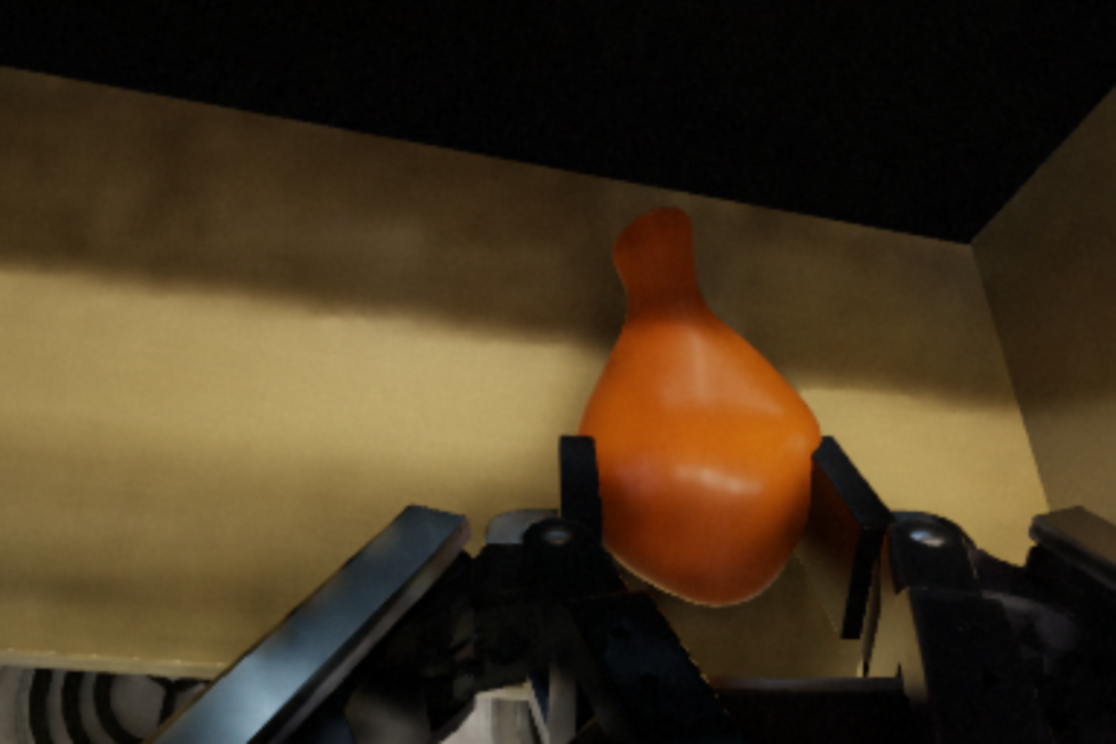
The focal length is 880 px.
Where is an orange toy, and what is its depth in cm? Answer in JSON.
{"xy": [690, 379], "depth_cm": 16.1}
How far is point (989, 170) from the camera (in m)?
0.225
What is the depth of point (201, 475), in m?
0.165
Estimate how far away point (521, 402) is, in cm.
18.9
